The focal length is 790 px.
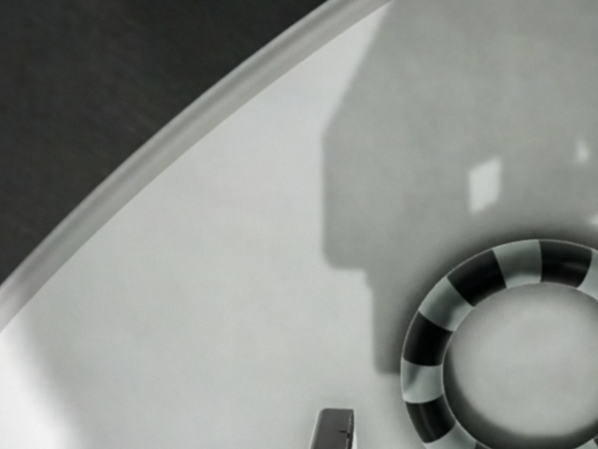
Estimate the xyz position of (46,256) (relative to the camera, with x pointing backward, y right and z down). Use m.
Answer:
(-0.184, -0.057, 0.007)

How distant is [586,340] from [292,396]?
68 millimetres

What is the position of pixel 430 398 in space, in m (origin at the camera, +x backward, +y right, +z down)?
(-0.170, 0.029, 0.038)

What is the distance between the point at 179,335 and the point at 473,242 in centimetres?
7.0

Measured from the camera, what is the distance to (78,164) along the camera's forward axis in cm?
129.4

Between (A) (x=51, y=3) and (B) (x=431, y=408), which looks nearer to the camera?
(B) (x=431, y=408)

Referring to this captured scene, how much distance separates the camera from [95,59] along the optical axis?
4.132 feet

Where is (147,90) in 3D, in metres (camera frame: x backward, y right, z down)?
(-1.260, -0.235, -0.209)

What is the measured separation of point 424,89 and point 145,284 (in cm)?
7.6

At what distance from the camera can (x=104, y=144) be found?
4.211ft

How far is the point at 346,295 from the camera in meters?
0.178

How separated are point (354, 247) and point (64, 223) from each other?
0.065 metres

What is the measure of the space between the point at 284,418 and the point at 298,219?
1.88 inches

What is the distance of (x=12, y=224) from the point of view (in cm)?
132.5

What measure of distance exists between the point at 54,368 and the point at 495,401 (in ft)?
0.338

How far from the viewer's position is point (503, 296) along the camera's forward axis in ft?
0.570

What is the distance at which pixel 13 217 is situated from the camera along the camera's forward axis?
132.3 centimetres

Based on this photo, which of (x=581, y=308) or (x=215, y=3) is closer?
(x=581, y=308)

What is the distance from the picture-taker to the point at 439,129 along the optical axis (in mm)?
168

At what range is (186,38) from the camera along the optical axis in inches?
48.74

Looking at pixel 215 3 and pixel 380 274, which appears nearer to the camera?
pixel 380 274
